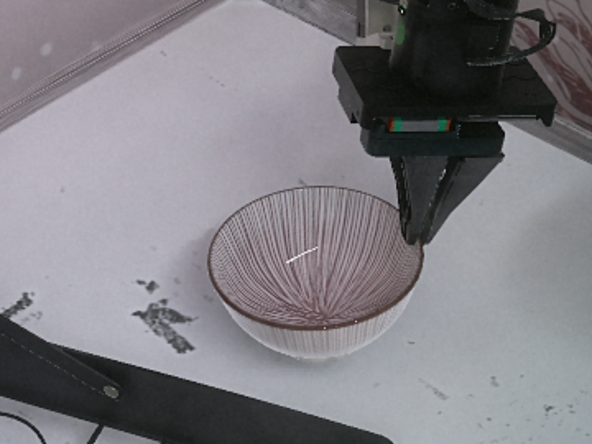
distance camera to the purple striped bowl at (333, 282) ... 88.7 cm
camera proximity pixel (41, 418) vs pixel (0, 9) ... pixel (41, 418)
pixel (291, 28) observed depth ... 112.4 cm
pixel (263, 37) distance from viewpoint ... 111.7 cm
